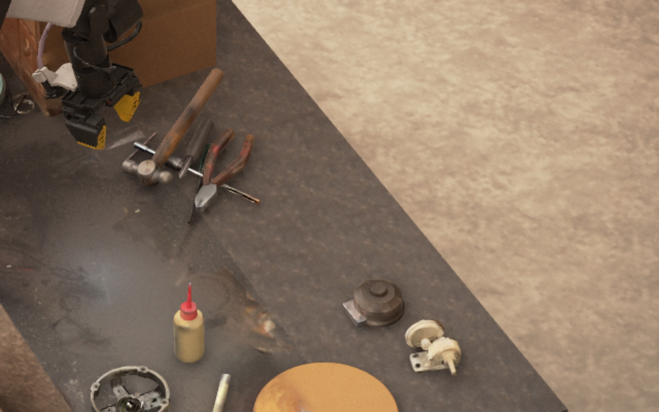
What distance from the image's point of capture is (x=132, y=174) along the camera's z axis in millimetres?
3341

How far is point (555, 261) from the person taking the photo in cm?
390.7

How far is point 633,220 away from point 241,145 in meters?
0.915

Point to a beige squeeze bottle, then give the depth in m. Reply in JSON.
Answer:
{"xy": [185, 340], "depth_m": 3.027}

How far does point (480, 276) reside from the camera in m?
3.871

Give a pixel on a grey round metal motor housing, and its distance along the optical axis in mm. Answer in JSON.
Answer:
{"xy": [144, 404], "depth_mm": 2993}

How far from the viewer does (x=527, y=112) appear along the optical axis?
420.9cm

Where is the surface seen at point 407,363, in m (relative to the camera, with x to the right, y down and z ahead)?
(0.110, 0.222, 3.077)

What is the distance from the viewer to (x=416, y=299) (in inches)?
124.88

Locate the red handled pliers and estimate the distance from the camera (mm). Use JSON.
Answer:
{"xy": [207, 189], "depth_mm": 3289}

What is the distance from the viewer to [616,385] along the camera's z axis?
145.17 inches

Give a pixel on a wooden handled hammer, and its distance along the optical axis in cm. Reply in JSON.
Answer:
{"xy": [146, 170], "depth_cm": 331.0}

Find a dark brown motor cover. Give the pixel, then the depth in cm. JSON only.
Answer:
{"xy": [385, 306], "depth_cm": 311.5}

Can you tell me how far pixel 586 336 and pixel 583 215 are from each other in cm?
30.8

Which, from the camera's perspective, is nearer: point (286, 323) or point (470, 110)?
point (286, 323)

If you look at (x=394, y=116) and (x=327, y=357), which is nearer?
(x=327, y=357)

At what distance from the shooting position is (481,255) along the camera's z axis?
3910mm

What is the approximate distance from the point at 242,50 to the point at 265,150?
25.2cm

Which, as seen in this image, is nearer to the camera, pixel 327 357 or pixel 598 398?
pixel 327 357

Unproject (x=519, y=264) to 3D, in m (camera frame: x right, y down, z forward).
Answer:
(0.340, 0.104, 3.898)

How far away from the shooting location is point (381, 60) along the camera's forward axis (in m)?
4.313

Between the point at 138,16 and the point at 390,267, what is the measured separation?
52.3 cm
